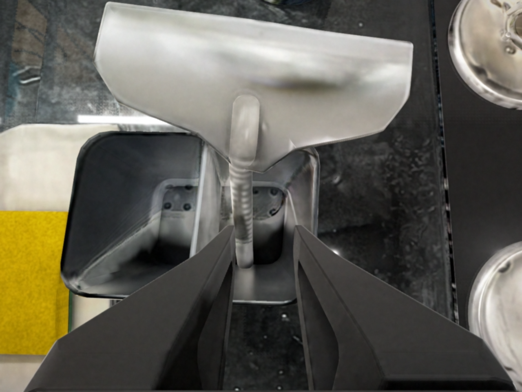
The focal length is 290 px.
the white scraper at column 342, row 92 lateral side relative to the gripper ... Right.
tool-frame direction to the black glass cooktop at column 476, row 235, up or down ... Down.
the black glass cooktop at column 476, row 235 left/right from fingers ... 7 in to the right.
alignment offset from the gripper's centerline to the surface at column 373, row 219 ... 4 in to the right; 3 in down.
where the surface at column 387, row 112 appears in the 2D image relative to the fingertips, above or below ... Above.
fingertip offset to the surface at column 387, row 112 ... 2 in to the right; 2 in up; 2 in forward.
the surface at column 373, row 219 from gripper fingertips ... 7 in.
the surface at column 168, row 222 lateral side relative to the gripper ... Left.
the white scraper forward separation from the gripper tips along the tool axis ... 2 in.
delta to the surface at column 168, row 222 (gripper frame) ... 3 in to the left; 3 in down; 4 in forward.
